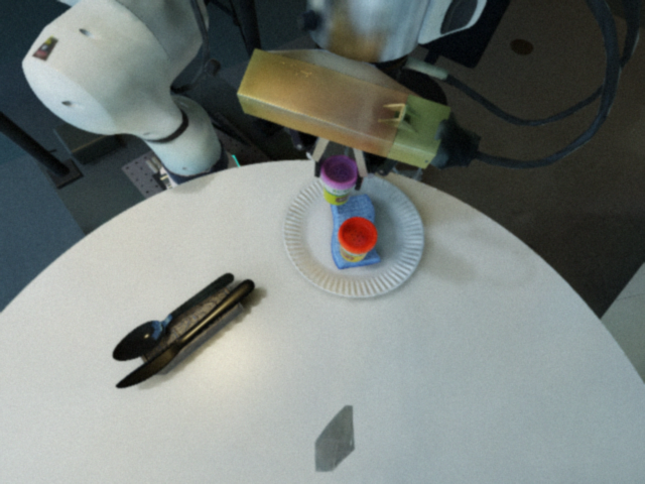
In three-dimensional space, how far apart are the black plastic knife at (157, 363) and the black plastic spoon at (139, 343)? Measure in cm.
3.5 cm.
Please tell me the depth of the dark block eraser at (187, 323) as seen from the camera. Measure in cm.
35.4 cm.
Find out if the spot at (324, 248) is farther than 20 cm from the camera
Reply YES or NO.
YES.
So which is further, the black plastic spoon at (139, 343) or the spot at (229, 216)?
The spot at (229, 216).
